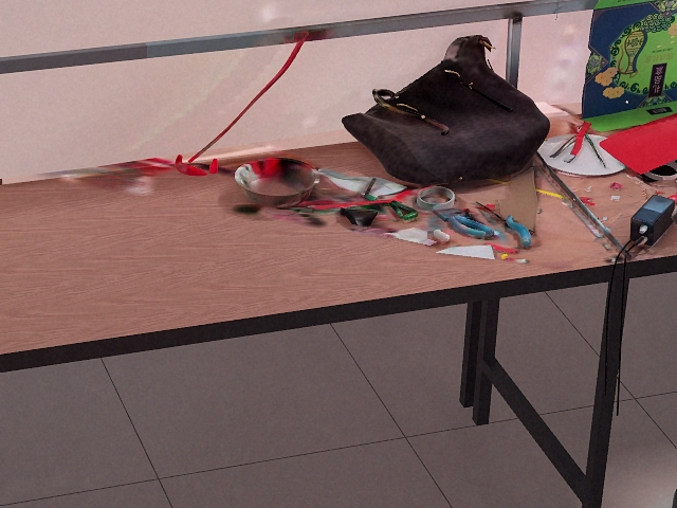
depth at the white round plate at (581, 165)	4.62 m
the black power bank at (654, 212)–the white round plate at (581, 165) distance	0.31 m
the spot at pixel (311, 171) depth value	4.47 m
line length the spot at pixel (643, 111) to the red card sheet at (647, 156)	0.26 m
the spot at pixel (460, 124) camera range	4.59 m
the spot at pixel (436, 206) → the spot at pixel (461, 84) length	0.37 m
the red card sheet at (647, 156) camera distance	4.63 m
